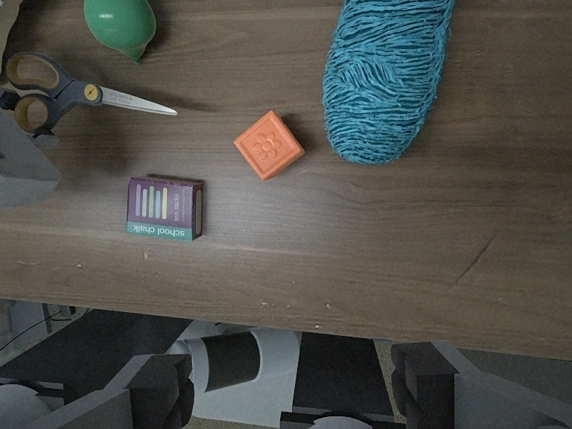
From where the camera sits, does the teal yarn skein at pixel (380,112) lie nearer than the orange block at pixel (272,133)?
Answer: yes
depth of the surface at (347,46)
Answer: Depth: 28.0 cm.
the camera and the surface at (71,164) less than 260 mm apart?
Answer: no
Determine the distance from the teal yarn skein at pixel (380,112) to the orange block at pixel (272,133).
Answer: Close to 11.1 cm.
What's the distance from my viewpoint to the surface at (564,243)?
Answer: I'd say 35.6 cm.
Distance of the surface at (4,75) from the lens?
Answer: That's 41.1 cm.
